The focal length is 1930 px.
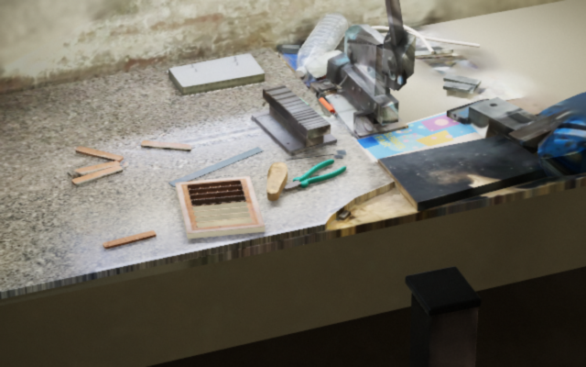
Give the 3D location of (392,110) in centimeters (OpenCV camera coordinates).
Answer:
(24.7, -18.1, 480.0)

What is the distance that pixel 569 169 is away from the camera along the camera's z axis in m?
4.645

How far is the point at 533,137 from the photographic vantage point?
4.645m

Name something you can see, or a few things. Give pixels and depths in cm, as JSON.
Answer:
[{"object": "dark grooved metal block", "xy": [313, 129], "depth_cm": 468.7}, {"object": "dark grey machine", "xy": [368, 87], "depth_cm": 486.8}, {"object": "black board", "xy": [461, 167], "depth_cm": 464.6}, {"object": "white rectangular block", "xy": [199, 75], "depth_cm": 502.7}, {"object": "clear plastic bottle", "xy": [324, 40], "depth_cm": 513.6}, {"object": "tan wooden block", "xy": [272, 189], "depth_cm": 453.3}]

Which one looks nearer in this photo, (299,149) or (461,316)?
(461,316)

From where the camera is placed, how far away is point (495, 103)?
191.63 inches

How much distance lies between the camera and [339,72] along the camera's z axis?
4.972m

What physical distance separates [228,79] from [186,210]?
0.641 meters

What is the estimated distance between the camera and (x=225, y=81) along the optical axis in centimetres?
500.9

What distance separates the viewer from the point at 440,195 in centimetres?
453.2

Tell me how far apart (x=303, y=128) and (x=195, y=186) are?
321 millimetres

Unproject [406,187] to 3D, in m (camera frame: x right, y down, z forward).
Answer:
(0.269, 0.010, 4.565)

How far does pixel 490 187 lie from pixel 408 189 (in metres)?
0.198

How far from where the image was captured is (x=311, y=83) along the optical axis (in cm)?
502.7

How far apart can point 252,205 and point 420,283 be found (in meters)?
0.822

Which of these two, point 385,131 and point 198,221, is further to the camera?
point 385,131

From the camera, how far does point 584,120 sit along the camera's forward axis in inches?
184.40

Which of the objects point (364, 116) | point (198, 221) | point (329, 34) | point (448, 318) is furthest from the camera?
point (329, 34)
